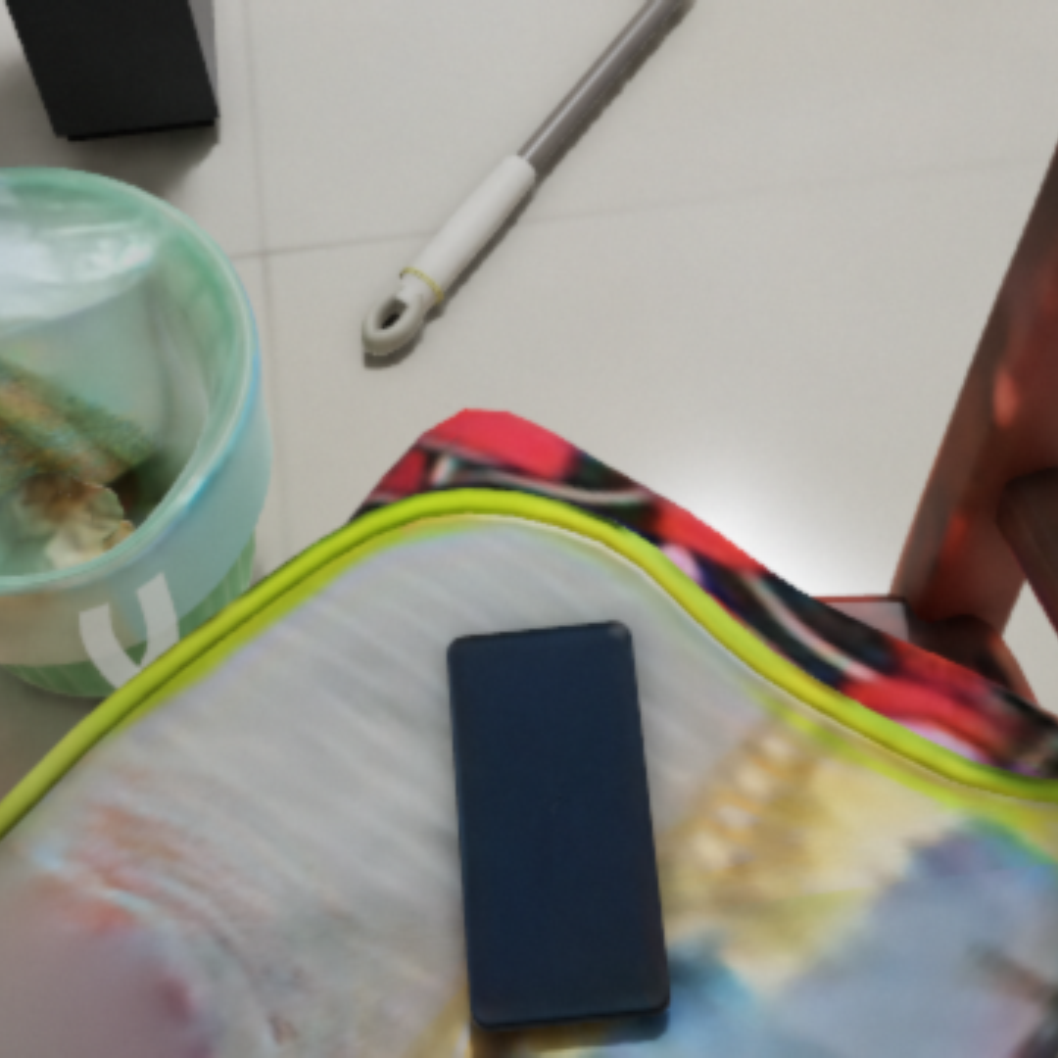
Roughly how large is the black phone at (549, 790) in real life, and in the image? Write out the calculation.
True size ~ 15.4 cm
Edge pixels: (533, 629), (573, 1025)
Size in the image = sqrt((573 - 533)**2 + (1025 - 629)**2) = 398 px
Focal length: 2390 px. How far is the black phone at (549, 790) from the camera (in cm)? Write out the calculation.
Depth = focal length * true size / size in the image = 2390 * 15.4 / 398 = 92.5 cm
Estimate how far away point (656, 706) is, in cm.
90.6
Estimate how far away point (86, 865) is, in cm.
89.6
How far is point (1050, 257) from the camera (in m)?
0.764
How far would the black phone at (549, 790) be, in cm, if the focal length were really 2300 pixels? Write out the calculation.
Depth = focal length * true size / size in the image = 2300 * 15.4 / 398 = 89.0 cm
